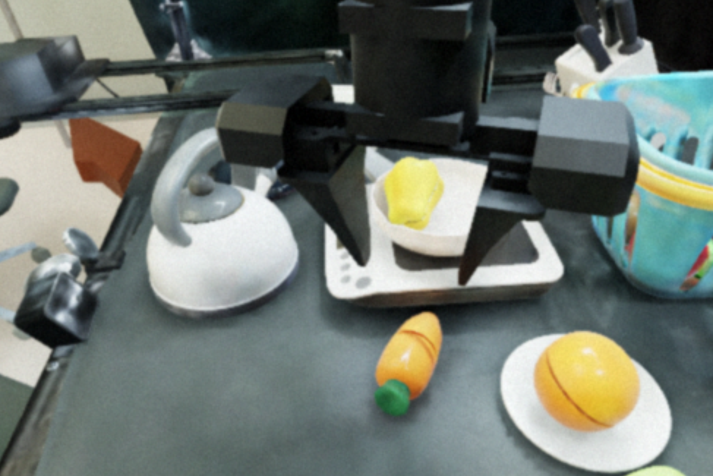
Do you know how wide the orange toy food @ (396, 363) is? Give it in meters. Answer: about 0.03 m
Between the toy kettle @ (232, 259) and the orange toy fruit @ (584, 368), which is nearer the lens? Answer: the orange toy fruit
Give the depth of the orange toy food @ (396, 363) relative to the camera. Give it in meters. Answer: about 0.31 m
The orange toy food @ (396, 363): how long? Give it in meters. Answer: about 0.05 m
